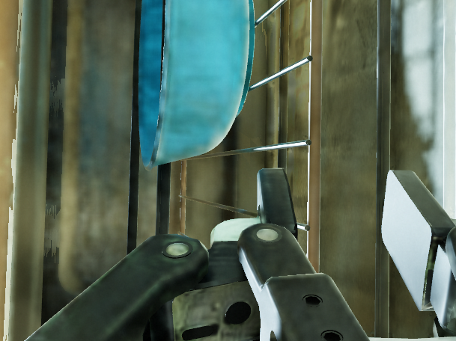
To face point <413, 48> head-on, the hand should translate 0.06 m to the right and 0.02 m up.
Comparing distances from the fingertips to point <86, 232> and to the blue bowl located at <204, 80>, the shorter one belongs to the blue bowl located at <204, 80>.
In the pointing direction, the distance still to close between the jaws and point <413, 48> is 0.13 m.
